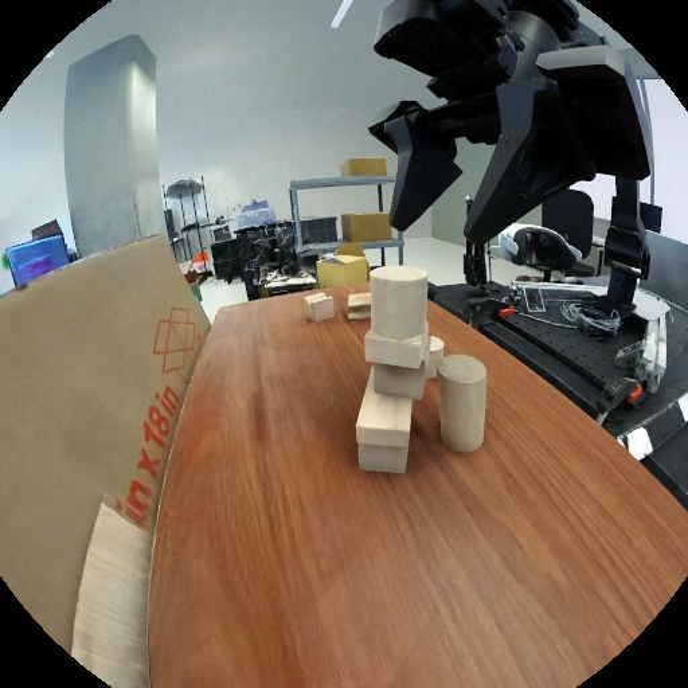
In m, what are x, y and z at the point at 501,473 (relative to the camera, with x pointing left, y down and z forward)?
(-0.102, 0.084, 0.152)

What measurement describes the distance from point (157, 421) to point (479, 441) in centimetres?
26.4

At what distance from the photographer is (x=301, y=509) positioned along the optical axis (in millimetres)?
146

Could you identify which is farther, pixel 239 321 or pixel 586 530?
pixel 239 321

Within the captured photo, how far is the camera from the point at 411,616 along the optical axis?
86 millimetres

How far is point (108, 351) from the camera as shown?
179mm

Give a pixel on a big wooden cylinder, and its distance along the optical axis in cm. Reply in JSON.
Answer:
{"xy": [461, 433], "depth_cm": 16.5}

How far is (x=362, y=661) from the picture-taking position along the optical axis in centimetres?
6.7

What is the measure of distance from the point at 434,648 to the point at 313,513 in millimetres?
101

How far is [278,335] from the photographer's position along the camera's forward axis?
0.356m

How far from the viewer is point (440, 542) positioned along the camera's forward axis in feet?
0.394

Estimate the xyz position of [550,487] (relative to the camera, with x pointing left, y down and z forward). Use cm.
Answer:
(-13.2, 9.1, 13.3)

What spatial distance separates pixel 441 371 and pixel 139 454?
0.739 feet

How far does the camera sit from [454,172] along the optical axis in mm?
161

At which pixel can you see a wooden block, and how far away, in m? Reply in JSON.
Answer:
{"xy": [401, 348], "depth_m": 0.139}

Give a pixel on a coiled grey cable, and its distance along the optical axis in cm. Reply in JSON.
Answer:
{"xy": [609, 325], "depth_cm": 31.7}

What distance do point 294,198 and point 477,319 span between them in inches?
61.86

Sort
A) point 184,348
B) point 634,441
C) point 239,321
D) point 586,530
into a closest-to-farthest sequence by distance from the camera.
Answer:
1. point 586,530
2. point 634,441
3. point 184,348
4. point 239,321

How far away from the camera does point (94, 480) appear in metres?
0.114

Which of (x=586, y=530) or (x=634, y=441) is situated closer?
(x=586, y=530)
